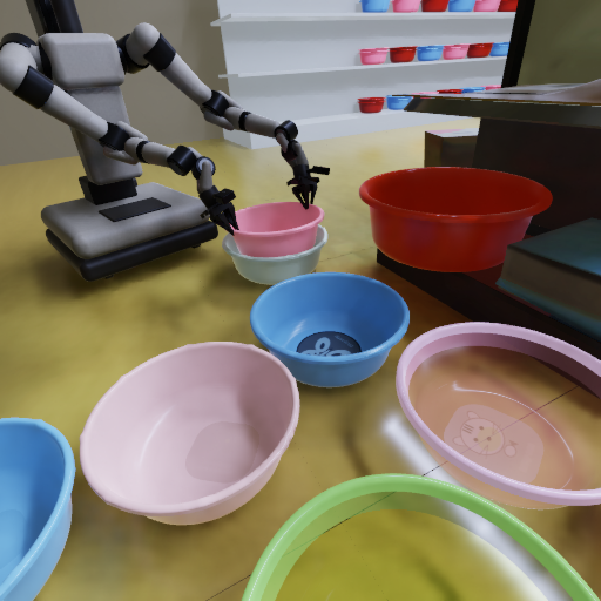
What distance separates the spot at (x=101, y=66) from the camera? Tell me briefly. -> Maybe 109.4 centimeters.
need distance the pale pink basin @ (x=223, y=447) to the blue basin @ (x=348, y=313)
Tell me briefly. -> About 46.9 centimeters, straight-line.
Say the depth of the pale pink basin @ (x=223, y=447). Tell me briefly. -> Maybe 68.7 centimeters.
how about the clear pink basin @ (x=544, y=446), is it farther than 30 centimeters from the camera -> Yes
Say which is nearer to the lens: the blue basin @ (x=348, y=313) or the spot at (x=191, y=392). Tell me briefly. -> The spot at (x=191, y=392) is nearer.
